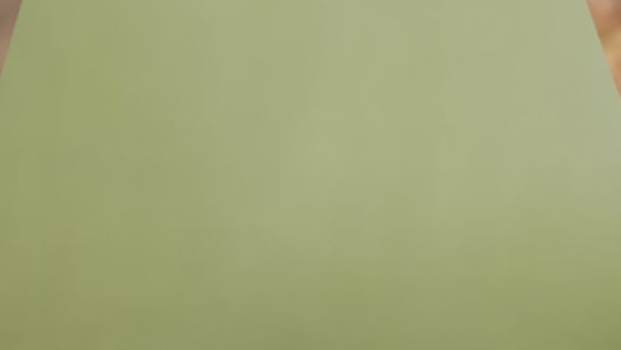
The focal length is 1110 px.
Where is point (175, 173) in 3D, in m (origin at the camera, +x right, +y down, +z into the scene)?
(-0.014, 0.000, 0.116)

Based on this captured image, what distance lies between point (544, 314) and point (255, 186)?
0.034 metres

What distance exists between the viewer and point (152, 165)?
115 millimetres

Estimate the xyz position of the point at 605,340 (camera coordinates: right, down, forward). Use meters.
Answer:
(0.031, 0.018, 0.122)

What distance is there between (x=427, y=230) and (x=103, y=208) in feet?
0.112

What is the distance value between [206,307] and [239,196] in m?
0.013

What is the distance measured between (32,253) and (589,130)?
0.060 m

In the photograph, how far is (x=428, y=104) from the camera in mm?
116

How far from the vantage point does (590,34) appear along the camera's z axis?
4.58 inches

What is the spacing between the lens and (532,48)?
116mm

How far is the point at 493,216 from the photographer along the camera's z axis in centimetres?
11.9

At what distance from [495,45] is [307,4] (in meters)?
0.020

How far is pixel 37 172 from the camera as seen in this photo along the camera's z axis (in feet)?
0.376

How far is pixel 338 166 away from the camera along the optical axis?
11.7cm

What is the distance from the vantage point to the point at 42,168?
4.51 inches

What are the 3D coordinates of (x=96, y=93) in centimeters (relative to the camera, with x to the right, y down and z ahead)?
(-2.2, -0.8, 11.4)

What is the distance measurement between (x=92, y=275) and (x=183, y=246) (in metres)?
0.010

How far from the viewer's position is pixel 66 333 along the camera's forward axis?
11.8cm
